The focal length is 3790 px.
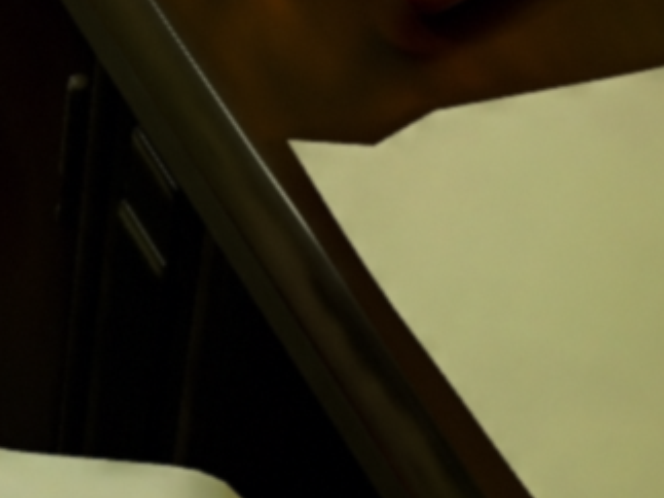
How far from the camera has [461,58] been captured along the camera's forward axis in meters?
0.61

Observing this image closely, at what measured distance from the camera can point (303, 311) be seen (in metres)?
0.57

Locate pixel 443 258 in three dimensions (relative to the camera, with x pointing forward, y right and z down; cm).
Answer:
(57.5, 1.7, 0.1)

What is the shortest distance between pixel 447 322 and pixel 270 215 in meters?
0.03

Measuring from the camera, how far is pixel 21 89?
0.69 meters

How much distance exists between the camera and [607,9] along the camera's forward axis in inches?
24.30

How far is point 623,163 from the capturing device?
593 mm

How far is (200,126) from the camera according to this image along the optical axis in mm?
594

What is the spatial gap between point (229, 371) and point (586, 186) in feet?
0.29

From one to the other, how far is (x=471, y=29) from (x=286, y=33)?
30 mm

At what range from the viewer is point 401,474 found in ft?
1.83

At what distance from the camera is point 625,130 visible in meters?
0.60

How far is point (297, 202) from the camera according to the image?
1.914 feet

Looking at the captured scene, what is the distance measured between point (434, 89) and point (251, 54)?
30 mm

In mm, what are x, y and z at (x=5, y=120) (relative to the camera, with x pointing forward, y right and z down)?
(700, -60, -24)

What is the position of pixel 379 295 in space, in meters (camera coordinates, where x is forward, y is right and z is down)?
(0.574, 0.007, 0.007)

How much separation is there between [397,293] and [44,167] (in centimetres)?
13.8
